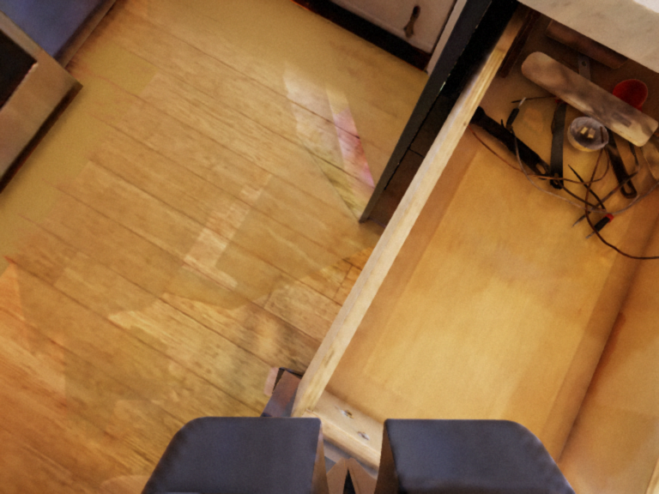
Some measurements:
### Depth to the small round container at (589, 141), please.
about 37.9 cm

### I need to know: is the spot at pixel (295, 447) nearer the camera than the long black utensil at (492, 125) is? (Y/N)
Y

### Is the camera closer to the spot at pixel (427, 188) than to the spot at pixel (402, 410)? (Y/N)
Y

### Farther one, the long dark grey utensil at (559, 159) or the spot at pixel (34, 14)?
the spot at pixel (34, 14)

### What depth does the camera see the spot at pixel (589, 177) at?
about 37.6 cm

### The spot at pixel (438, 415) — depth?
about 32.9 cm

